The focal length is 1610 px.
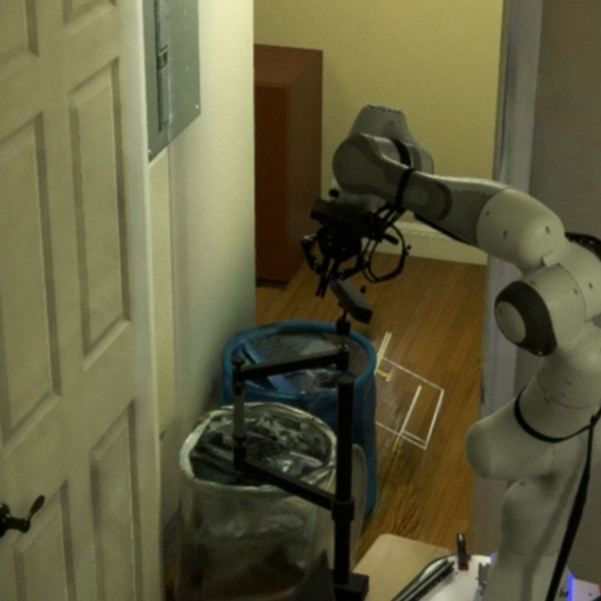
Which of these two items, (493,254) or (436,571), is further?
(436,571)

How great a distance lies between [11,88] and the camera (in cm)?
280.3

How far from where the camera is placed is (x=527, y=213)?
2420mm

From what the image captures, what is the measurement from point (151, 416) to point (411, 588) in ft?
3.372

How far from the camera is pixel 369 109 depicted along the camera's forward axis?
2.705m

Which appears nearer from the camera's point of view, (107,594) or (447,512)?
(107,594)

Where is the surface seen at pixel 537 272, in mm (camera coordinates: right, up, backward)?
(357, 42, -2421)

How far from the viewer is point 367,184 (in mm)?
2587

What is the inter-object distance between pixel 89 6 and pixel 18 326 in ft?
2.079

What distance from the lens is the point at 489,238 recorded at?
245.4 centimetres

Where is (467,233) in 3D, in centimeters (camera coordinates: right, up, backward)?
(25.9, 10.4, -249.5)

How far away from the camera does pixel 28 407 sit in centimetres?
305.1

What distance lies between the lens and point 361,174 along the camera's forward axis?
2.590 metres

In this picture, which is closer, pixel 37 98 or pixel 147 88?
pixel 37 98

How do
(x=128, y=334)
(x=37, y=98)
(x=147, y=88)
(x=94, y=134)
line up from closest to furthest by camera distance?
(x=37, y=98), (x=94, y=134), (x=128, y=334), (x=147, y=88)

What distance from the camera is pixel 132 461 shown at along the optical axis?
3641mm

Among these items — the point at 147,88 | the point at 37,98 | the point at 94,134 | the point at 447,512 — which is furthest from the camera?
the point at 447,512

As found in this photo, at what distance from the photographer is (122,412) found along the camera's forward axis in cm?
354.3

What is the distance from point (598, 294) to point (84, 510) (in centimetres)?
140.0

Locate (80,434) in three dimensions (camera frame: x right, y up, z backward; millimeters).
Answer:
(-453, -277, -3312)

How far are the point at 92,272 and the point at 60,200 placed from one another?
24.3 cm

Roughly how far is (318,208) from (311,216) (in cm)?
1.7

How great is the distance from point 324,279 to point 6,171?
1.944 feet
